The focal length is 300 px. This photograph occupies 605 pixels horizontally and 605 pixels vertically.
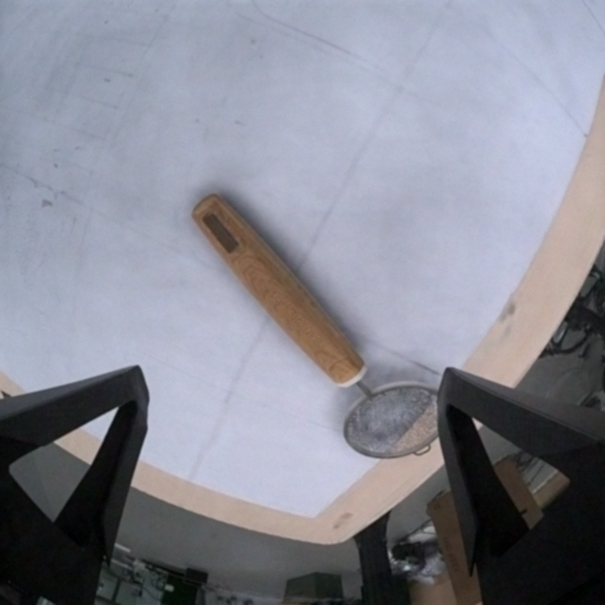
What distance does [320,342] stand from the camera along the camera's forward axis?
0.149 meters

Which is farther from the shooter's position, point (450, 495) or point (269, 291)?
point (450, 495)

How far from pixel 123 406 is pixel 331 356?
10.1 centimetres

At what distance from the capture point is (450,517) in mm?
1133

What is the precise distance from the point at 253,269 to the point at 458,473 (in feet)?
0.376

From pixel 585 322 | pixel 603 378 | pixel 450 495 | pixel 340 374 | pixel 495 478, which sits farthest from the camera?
pixel 450 495

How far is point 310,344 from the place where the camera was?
0.493ft

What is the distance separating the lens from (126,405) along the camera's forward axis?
0.264ft

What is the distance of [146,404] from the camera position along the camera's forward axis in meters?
0.089

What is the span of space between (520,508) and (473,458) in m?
1.550

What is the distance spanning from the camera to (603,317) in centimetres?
61.8

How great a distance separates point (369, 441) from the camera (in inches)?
7.74

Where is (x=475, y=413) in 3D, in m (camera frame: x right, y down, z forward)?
(0.044, 0.028, 0.065)

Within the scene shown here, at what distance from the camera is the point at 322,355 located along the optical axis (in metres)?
0.153

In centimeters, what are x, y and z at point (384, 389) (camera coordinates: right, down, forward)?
(4.7, 5.0, 16.6)

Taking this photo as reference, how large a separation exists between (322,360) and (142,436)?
3.78 inches

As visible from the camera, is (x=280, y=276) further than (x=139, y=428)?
Yes
